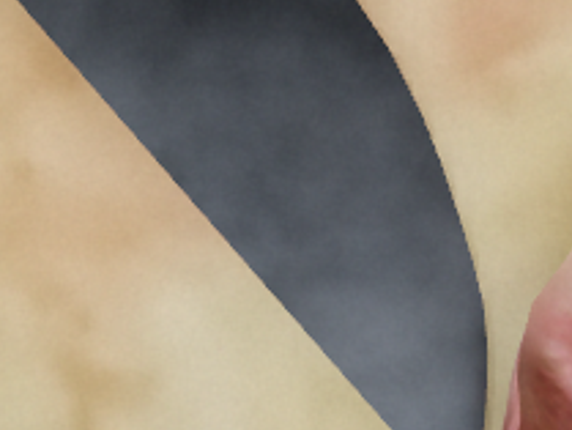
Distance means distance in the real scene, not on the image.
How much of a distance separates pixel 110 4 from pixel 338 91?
2.6 cm

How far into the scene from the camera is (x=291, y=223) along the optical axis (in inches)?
7.46

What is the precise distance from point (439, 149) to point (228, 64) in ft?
0.084

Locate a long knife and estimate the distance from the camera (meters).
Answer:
(343,195), 0.188 meters

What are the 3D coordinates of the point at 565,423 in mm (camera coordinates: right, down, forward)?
(31, 23, 181)

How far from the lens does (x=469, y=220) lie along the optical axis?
0.190m

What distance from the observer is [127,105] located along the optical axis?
0.186 meters

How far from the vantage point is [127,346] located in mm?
200

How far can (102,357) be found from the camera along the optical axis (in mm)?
201

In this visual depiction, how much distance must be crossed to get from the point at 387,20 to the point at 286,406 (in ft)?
0.162

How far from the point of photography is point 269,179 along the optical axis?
7.40 inches

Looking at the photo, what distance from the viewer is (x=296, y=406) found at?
0.200 meters

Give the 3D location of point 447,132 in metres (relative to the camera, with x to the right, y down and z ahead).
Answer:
(0.018, -0.009, 0.187)

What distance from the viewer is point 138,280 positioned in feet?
0.646
